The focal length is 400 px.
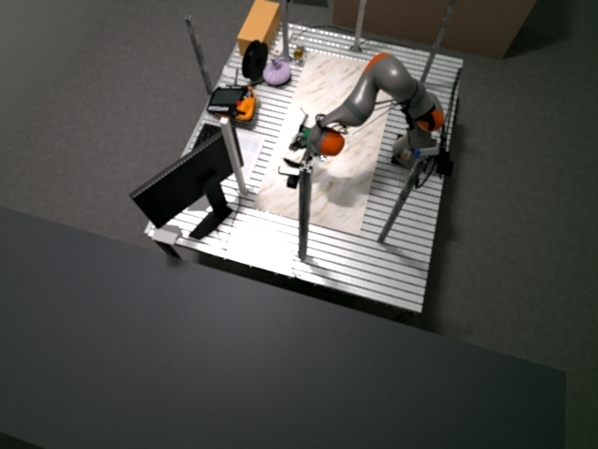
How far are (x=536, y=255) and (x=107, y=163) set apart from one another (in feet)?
10.92

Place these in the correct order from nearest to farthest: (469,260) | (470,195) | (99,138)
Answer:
(469,260) → (470,195) → (99,138)

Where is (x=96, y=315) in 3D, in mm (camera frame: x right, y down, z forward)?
(-995, 448, 1949)

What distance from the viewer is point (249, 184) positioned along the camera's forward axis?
2258 millimetres

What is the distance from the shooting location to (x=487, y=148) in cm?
322.0

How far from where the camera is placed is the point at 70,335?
1.91 metres

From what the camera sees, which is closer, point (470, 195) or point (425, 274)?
point (425, 274)

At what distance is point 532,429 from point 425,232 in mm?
1004

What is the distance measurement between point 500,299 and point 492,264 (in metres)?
0.26

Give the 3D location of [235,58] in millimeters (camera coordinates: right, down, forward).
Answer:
(-418, -1099, 2626)

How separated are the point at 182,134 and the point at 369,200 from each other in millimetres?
1832

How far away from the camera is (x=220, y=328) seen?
192.3 centimetres

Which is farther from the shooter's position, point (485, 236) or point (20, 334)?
point (485, 236)

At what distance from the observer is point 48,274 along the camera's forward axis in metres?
2.03

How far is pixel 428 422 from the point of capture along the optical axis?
5.776ft

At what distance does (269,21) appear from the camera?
2.56m

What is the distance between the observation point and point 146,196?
1666mm
